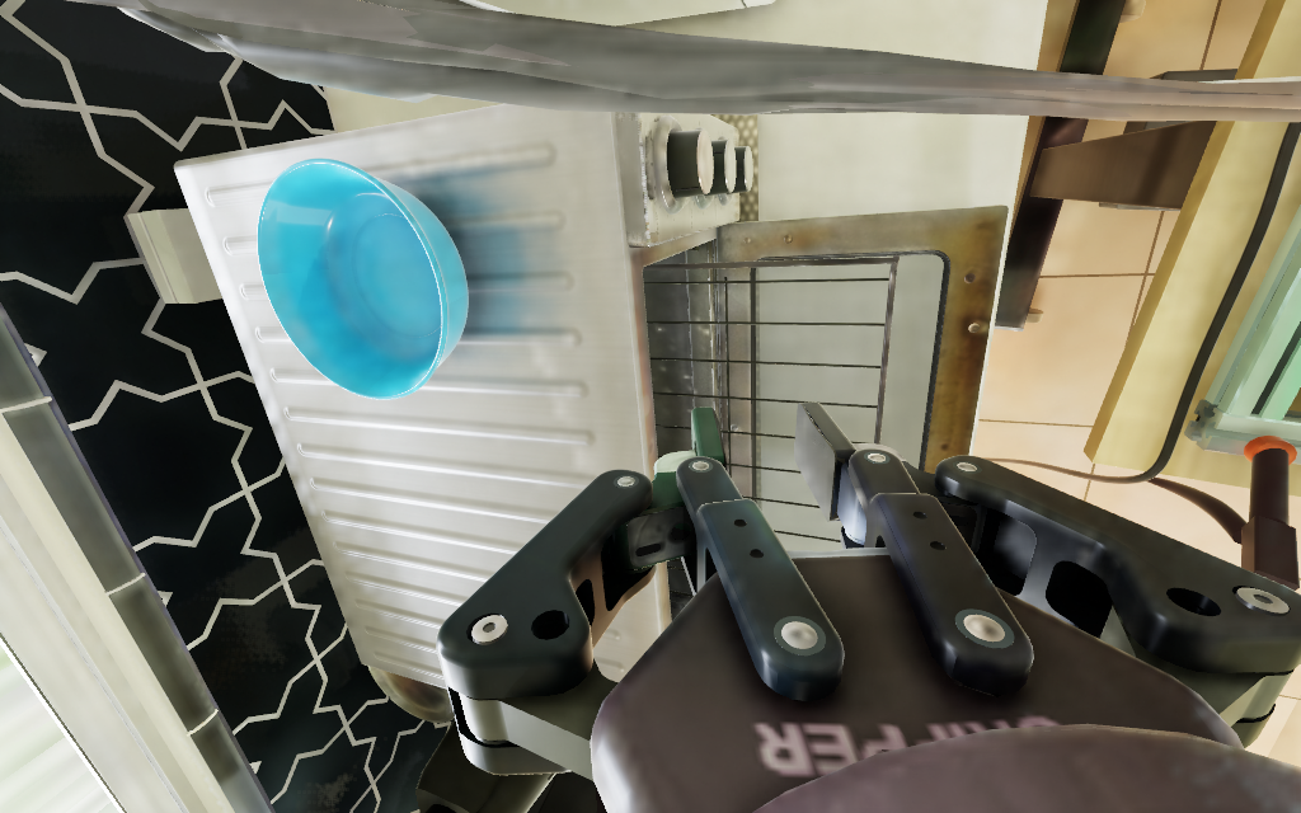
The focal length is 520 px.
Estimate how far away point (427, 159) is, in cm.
25.7
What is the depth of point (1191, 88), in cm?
4.9
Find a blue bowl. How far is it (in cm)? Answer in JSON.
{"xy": [361, 308], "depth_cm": 30.0}
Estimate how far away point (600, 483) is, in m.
0.120
